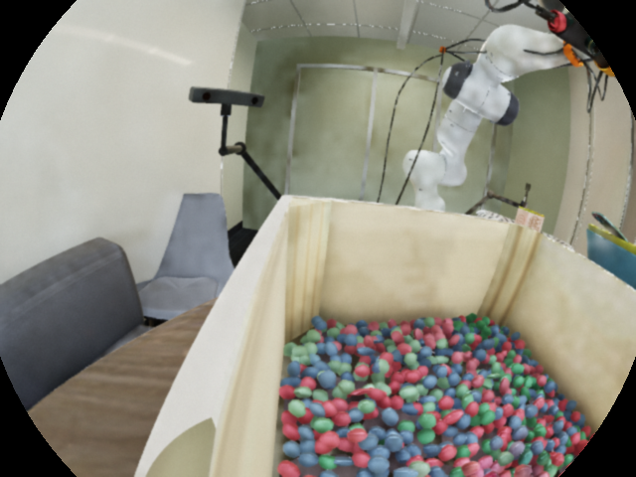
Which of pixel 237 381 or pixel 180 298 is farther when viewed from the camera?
pixel 180 298

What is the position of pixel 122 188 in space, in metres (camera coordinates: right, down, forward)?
(-1.014, -0.261, 0.896)

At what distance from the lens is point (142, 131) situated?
0.927 m

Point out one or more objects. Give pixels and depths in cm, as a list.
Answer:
- gravel (464, 430): 4.7 cm

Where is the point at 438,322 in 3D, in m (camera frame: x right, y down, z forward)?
(0.058, 0.040, 0.097)

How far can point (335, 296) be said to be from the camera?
100mm

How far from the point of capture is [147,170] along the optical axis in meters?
1.043

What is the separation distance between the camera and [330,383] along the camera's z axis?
0.215 feet

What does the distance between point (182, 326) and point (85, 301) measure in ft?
3.059

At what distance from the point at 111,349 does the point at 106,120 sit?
1.036m

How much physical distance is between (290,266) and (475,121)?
27.86 inches

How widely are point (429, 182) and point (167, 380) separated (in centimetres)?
77.7

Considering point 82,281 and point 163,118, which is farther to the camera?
point 163,118

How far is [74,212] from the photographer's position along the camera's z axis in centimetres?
62.6

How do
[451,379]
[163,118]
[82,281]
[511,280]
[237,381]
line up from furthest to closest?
[163,118] > [82,281] > [511,280] > [451,379] > [237,381]

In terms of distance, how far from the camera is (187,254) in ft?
4.477

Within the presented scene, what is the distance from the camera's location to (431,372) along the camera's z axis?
75 millimetres

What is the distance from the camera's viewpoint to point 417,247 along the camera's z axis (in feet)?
0.306
